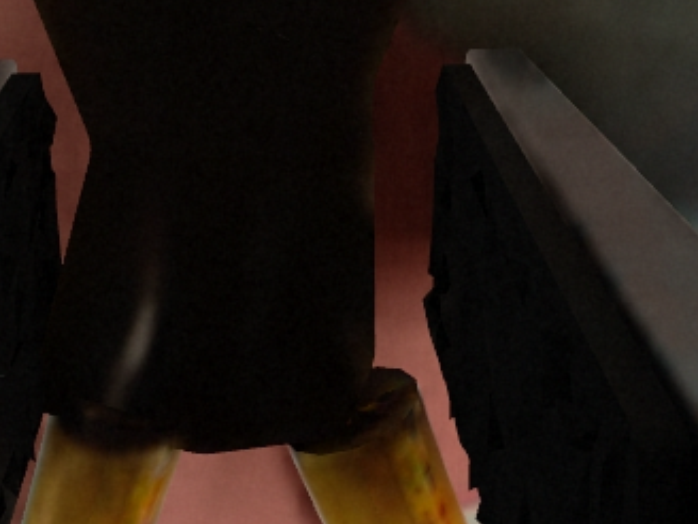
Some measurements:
The estimated depth of point (x=190, y=1) from the camera is 7.7 centimetres.
The estimated depth of point (x=130, y=271) from the camera is 8.3 centimetres.
The estimated depth of point (x=201, y=395) from the camera is 8.6 centimetres.
The estimated depth of point (x=186, y=175) from the camera is 8.0 centimetres.
The estimated depth of point (x=171, y=284) from the camera is 8.3 centimetres.
The estimated depth of point (x=599, y=88) from the camera is 11.1 centimetres.
Measured from the camera, point (x=188, y=414) is 8.7 centimetres away.
Measured point to point, point (x=188, y=414) and point (x=186, y=175) are 1.7 centimetres apart.
